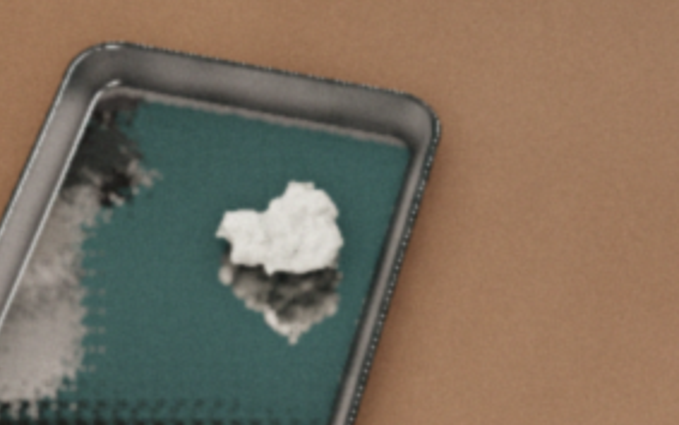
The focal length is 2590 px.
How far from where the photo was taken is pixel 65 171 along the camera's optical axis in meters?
1.348

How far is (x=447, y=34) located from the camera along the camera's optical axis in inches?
55.70

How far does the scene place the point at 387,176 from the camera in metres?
1.346

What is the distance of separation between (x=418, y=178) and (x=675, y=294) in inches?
5.60

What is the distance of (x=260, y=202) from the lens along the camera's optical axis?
4.378ft

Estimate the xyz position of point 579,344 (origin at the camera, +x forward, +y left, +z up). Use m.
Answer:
(1.277, -0.118, -0.065)

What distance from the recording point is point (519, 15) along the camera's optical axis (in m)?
1.424

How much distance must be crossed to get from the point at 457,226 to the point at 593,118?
10.6 centimetres

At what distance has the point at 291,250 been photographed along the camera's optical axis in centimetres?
127.5

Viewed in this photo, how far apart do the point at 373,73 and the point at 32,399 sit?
275mm

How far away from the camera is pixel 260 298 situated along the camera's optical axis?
4.244 ft

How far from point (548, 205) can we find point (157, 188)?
0.202m

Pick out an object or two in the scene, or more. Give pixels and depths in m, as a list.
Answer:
- metal tray (123, 178): 1.345 m
- crumpled white paper (303, 246): 1.276 m

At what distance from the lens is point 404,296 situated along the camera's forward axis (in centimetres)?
129.7

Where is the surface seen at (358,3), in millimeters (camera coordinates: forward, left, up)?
(1430, -11, 115)
